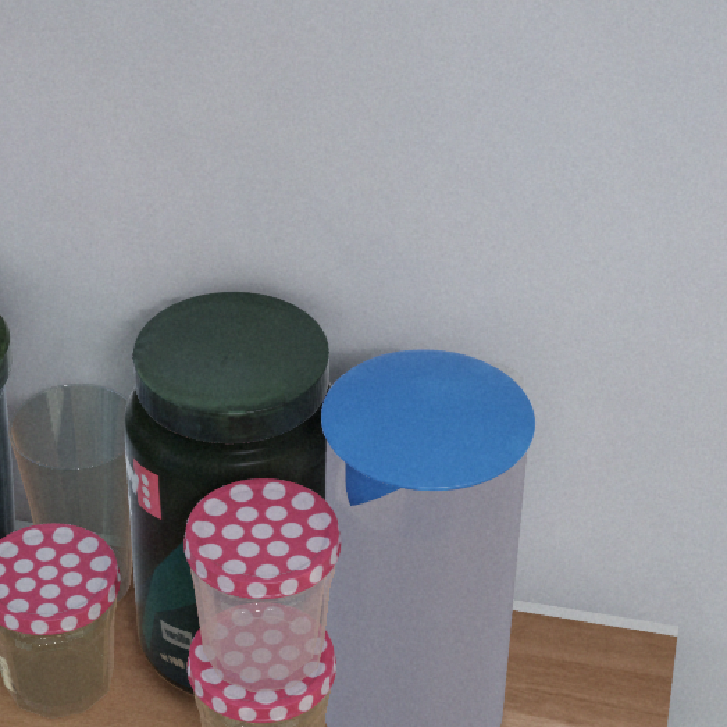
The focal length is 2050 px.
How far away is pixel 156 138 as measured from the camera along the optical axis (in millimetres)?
1164

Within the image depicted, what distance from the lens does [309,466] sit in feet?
3.805

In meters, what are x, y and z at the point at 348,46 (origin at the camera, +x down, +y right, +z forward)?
(-0.170, -0.008, 1.102)

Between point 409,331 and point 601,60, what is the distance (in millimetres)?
218

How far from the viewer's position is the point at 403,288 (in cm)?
119.5

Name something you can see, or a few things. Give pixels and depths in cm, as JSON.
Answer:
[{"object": "stacked jar", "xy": [295, 623], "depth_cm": 110.5}]

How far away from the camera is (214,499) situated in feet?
3.689

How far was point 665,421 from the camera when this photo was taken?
1.217 m

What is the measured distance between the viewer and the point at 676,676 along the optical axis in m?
1.347

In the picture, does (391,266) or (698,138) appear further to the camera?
(391,266)

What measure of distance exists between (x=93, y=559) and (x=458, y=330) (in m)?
0.258

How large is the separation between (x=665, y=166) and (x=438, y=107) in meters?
0.126

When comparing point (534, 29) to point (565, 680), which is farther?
point (565, 680)

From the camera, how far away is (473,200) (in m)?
1.147

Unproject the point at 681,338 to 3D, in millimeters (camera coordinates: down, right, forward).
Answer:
(-14, 182, 1177)

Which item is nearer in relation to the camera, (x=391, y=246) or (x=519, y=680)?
(x=391, y=246)

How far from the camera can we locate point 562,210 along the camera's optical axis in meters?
1.139

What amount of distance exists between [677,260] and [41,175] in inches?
14.59
